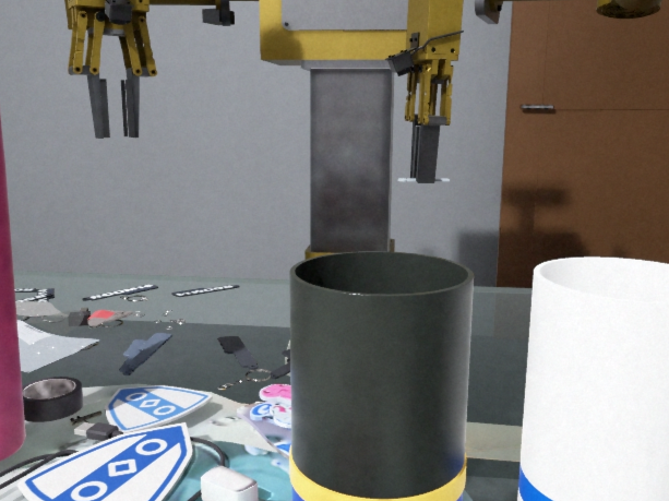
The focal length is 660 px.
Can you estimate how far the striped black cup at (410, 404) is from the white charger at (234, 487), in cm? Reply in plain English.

Somewhere around 13.5 cm.

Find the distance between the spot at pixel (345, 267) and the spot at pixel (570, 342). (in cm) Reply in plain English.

About 14.2 cm apart.

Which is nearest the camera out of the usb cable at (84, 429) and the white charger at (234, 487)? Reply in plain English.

The white charger is nearer the lens.

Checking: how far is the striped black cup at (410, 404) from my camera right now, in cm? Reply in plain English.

That's 33.7 cm.

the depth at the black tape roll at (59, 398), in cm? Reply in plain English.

That's 52.2 cm.

